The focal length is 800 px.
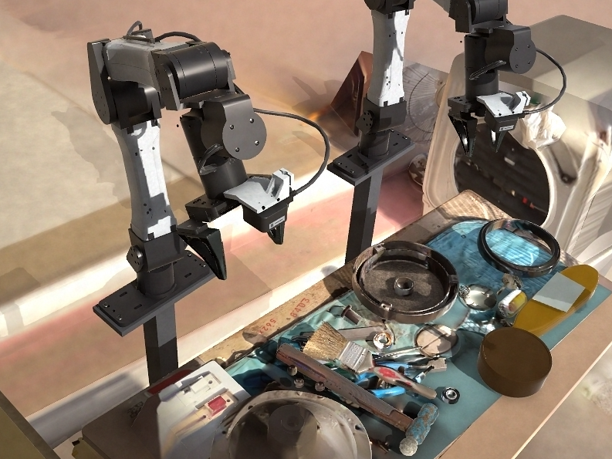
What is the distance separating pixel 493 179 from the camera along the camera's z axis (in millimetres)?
2407

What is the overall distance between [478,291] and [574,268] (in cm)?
19.1

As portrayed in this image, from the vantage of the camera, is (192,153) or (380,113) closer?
(192,153)

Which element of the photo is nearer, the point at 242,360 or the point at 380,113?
the point at 242,360

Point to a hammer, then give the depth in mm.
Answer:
[356, 393], 1230 mm

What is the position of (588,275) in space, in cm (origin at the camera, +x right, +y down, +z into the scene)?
(52.1, 8.4, 146.9)

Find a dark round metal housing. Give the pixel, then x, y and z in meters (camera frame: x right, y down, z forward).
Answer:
(390, 268), at (0.155, 0.072, 1.468)

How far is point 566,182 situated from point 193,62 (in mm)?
1465

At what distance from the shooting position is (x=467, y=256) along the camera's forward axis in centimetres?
153.6

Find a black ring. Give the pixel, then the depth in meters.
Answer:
(498, 261), 1.504 meters

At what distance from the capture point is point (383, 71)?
157.6 cm

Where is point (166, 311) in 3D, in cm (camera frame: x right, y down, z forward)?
(-24.8, 14.5, 142.1)

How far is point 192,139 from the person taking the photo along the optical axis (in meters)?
0.967

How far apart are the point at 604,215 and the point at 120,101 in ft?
5.200

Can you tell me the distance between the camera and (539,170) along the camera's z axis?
2248mm

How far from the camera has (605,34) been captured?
7.582 ft

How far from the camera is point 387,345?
4.389ft

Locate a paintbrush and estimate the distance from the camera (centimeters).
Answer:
[336,345], 129.4 centimeters

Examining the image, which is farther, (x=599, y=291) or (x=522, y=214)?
(x=522, y=214)

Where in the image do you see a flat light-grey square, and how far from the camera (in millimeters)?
[556,288], 1422 millimeters

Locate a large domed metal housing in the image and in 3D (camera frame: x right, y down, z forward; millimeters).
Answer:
[304,437], at (-2, 276, 1064)

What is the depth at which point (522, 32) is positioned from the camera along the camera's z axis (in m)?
1.244

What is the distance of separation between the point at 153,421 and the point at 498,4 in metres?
0.849
